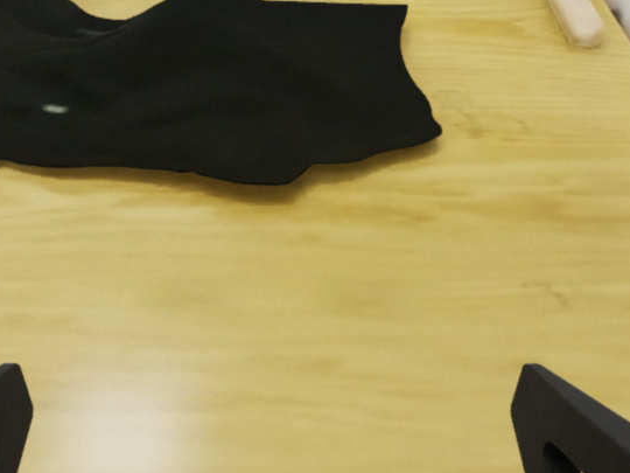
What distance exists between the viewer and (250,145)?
330mm

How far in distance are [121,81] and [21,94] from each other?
0.195 feet

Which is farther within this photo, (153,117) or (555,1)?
(555,1)

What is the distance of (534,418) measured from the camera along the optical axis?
0.109 m

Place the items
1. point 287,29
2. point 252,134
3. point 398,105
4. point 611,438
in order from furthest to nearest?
point 287,29 > point 398,105 > point 252,134 > point 611,438

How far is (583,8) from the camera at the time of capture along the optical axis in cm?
44.5

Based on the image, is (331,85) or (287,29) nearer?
(331,85)

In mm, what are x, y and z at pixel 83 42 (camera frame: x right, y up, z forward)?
(-153, 128, 369)

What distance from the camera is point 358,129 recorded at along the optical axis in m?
0.345

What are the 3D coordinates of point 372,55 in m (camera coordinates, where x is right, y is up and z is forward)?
(0.039, 0.124, 0.391)

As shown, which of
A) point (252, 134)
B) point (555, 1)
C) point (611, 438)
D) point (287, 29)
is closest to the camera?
point (611, 438)

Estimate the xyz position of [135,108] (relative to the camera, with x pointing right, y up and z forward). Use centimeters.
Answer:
(-11.0, 7.9, 34.5)

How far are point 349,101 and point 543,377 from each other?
0.915ft

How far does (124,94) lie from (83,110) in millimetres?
27

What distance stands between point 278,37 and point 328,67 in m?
0.048

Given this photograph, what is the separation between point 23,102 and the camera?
0.338 metres

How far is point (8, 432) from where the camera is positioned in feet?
0.342

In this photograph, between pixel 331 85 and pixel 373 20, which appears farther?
pixel 373 20

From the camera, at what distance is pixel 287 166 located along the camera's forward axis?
12.67 inches

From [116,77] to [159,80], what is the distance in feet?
0.088

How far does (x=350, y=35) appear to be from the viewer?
405 mm

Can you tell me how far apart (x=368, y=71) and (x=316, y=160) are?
0.092m

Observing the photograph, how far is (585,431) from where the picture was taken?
0.091 metres
